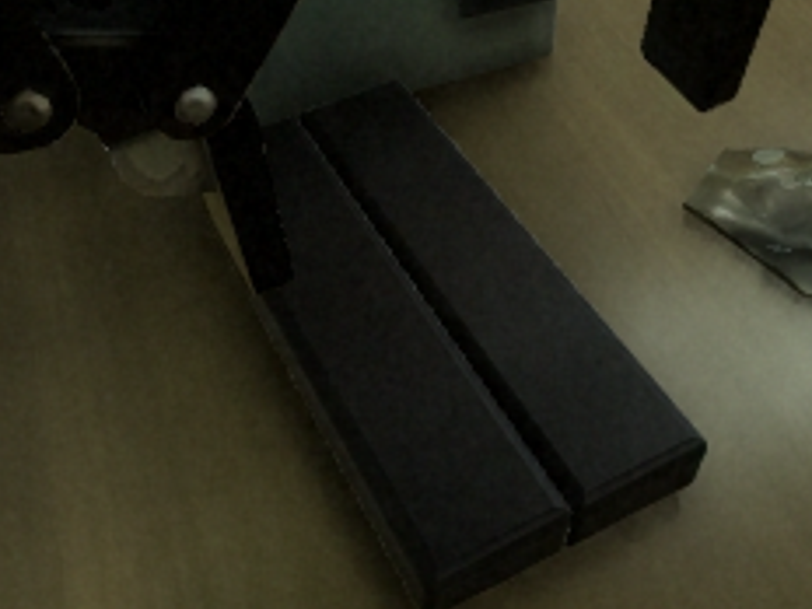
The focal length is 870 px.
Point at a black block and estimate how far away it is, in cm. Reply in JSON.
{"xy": [460, 404], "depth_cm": 18.7}
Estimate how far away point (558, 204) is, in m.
0.243
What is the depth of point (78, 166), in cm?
26.1
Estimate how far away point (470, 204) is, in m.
0.222
